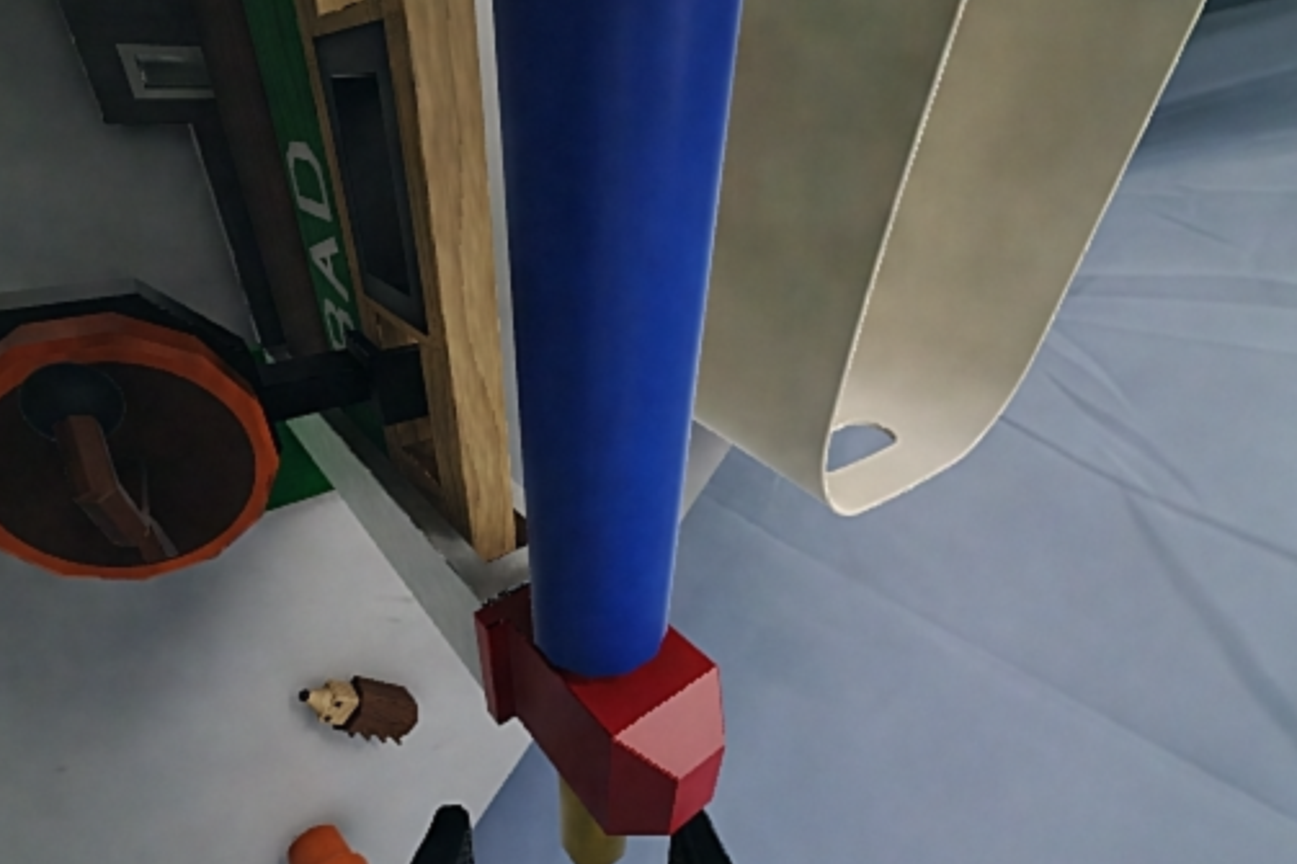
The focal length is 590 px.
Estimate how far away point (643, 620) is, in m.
0.09
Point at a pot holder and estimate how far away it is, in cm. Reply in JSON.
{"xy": [390, 375], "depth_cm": 12.5}
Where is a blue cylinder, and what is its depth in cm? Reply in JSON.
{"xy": [602, 27], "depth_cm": 4.6}
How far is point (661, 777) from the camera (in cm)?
8.5
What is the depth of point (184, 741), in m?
0.28
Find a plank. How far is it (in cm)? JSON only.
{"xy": [274, 50], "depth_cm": 11.7}
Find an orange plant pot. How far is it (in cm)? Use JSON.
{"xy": [60, 491], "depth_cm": 9.5}
